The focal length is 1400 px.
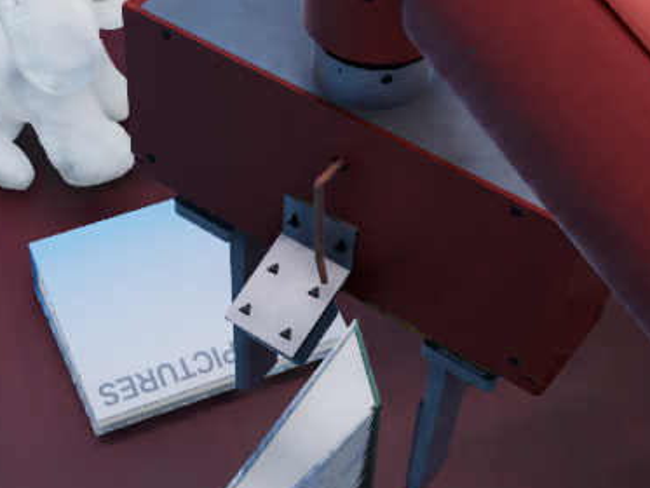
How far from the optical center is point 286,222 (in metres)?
0.450

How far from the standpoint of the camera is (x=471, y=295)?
42.4 cm

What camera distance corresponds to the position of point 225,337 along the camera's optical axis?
807mm

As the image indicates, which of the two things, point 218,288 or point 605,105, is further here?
point 218,288

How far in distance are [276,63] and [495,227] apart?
0.273 ft

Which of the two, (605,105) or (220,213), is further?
(220,213)

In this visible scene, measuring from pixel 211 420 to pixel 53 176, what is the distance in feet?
0.745

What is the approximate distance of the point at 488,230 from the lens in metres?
0.402

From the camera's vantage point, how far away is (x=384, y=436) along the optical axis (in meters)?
0.795

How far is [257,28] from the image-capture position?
434 millimetres

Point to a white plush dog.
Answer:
(21, 72)

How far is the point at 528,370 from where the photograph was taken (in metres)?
0.429

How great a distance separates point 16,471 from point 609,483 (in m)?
0.322

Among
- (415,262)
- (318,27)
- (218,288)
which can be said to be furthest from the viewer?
(218,288)

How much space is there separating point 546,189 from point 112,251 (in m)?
0.602

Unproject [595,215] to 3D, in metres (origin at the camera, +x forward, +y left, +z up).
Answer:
(0.238, -0.045, 0.005)

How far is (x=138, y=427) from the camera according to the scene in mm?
792

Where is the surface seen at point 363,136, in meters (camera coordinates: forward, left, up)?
(0.410, -0.011, 0.031)
